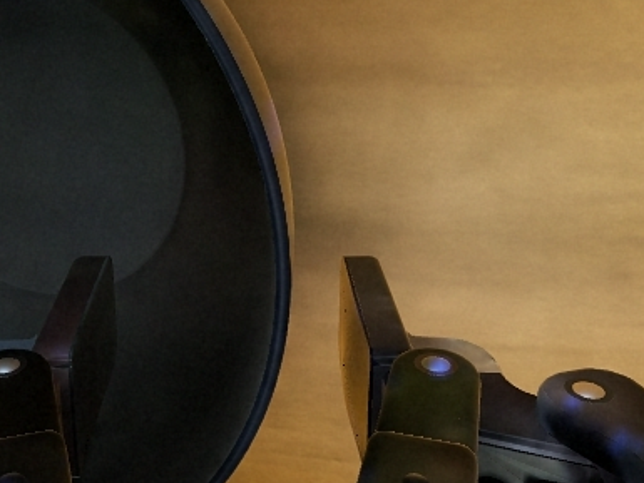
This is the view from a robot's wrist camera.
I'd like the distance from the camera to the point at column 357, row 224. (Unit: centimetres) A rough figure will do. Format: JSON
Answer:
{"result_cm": 21}
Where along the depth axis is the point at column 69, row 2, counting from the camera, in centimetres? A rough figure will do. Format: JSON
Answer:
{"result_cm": 20}
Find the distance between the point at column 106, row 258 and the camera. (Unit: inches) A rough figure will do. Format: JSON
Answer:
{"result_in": 6}
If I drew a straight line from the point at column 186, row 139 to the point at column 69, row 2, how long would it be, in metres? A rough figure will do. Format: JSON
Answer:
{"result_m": 0.04}
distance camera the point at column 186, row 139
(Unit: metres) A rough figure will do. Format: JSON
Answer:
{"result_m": 0.21}
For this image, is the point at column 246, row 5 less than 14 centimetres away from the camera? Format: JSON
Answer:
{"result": false}
